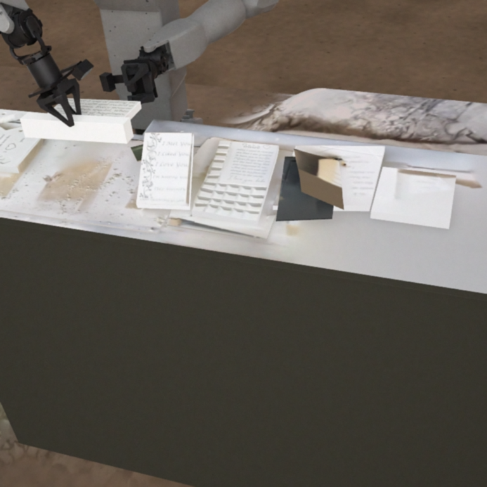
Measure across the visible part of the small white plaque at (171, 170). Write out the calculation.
Physical size ≈ 11.9 cm
Edges: (140, 169), (192, 172)
Size in pixels = √((192 − 140)² + (172 − 169)²) = 52 px
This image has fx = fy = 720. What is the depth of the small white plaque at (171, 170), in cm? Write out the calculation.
Depth = focal length × physical size ÷ size in pixels = 720 × 11.9 ÷ 52 = 164.8 cm
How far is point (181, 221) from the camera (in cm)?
158.0
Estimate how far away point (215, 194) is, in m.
1.619
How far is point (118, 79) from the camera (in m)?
1.829
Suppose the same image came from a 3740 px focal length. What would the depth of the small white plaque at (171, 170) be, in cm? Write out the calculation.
Depth = focal length × physical size ÷ size in pixels = 3740 × 11.9 ÷ 52 = 855.9 cm
